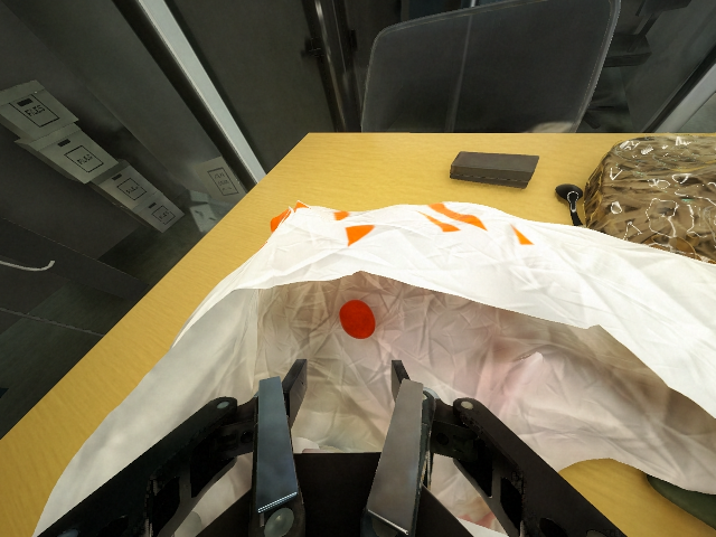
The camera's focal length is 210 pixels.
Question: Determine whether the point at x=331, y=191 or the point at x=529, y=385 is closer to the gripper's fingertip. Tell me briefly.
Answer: The point at x=529, y=385.

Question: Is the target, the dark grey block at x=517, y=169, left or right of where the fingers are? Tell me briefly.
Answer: Right, as far as I can tell.

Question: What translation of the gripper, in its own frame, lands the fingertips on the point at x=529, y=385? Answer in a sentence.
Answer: You'd move 15.5 centimetres right, 3.0 centimetres down and 3.2 centimetres forward.

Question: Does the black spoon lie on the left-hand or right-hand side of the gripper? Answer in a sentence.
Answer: I'd say right.

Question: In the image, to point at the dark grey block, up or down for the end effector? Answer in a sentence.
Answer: Shift up.

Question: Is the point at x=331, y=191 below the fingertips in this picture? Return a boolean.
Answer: False.

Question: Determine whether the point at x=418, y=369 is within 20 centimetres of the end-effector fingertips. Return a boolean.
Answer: True

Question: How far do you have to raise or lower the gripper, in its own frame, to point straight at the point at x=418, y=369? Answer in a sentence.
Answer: In the gripper's frame, the vertical correction needed to align with the point at x=418, y=369 is 4.3 centimetres down.

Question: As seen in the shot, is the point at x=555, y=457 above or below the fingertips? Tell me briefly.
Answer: The point at x=555, y=457 appears below the fingertips in the shot.

